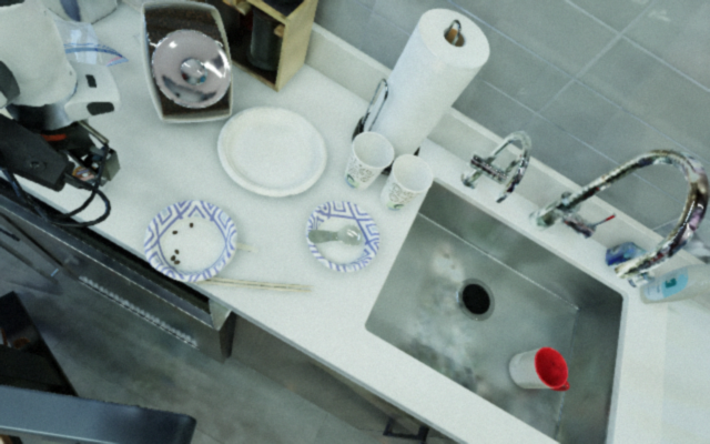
Find the depth of the mug near (538,363).
(A) 1.852m (B) 3.393m (C) 1.010m (D) 0.551m
C
Tell me which of the dish soap bottle near (672,282) and the bowl near (203,251) sits nearer to the lens.
(A) the dish soap bottle (B) the bowl
B
Can you see whether the silver lid near (188,73) or the paper cup near (363,157) is farther from the camera?
(A) the paper cup (B) the silver lid
A
How far is the white plate near (264,133) from me, looking through this camera?
(A) 1.632m (B) 0.884m
B
What's the distance from my viewpoint to the surface at (196,48)?
(A) 1.305m (B) 2.448m (C) 4.590m (D) 0.696m
D
